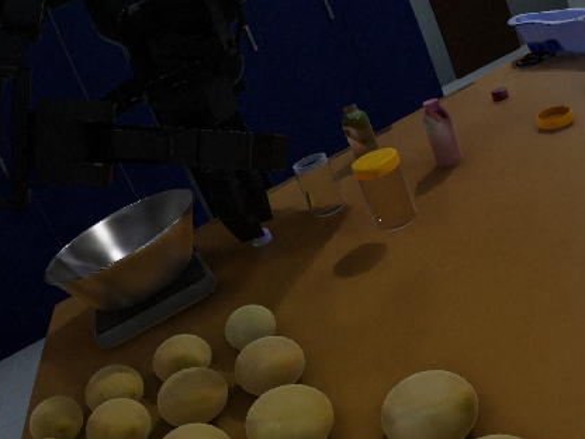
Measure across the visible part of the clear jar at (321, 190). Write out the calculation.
Physical size ≈ 7.3 cm
Edge pixels: (306, 156), (332, 213)
Size in the image = √((332 − 306)² + (213 − 156)²) = 63 px
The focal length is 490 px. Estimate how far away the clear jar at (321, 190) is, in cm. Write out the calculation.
Depth = focal length × physical size ÷ size in the image = 490 × 7.3 ÷ 63 = 56.8 cm
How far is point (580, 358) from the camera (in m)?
0.224
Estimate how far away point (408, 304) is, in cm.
34.0
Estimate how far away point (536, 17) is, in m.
0.867
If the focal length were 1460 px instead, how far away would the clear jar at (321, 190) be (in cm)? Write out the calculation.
Depth = focal length × physical size ÷ size in the image = 1460 × 7.3 ÷ 63 = 169.2 cm
